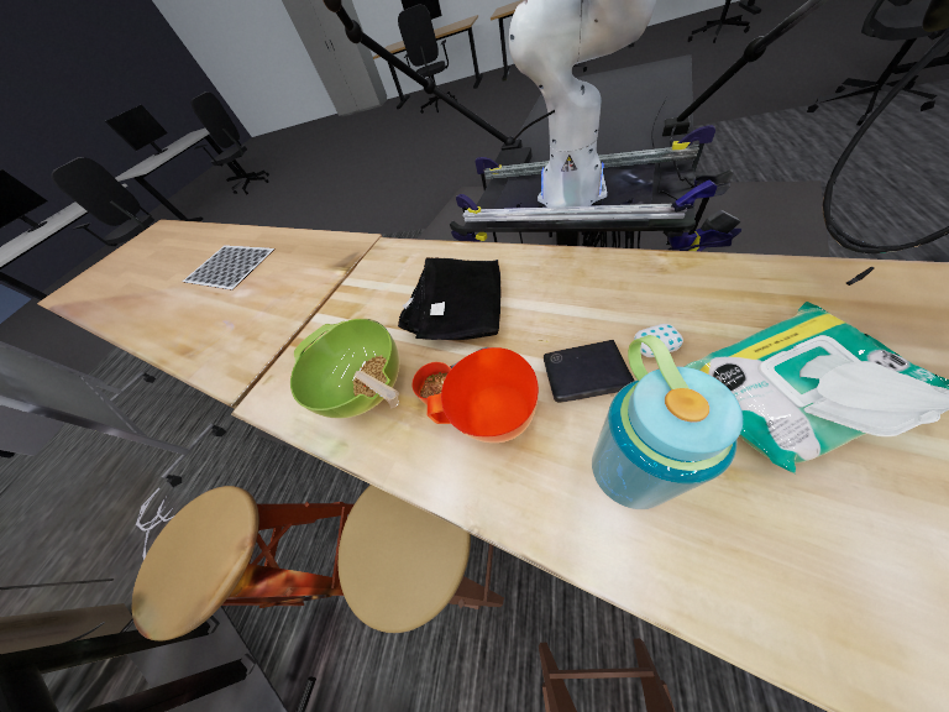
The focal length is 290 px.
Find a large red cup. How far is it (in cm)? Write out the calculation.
Pixel: (466, 399)
Opposite edges: (468, 436), (504, 348)
Span in the image = sqrt((504 - 468)^2 + (436 - 348)^2) = 95 px
Physical span ≈ 14.3 cm
Depth = focal length * physical span / span in the image = 290 * 14.3 / 95 = 43.7 cm
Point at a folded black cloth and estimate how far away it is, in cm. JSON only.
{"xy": [466, 309], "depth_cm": 56.7}
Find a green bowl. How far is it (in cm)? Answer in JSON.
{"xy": [341, 359], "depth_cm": 57.6}
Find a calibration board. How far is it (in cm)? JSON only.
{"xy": [215, 275], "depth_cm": 97.6}
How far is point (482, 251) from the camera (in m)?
0.717
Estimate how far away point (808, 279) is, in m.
0.469
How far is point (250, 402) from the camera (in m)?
0.610
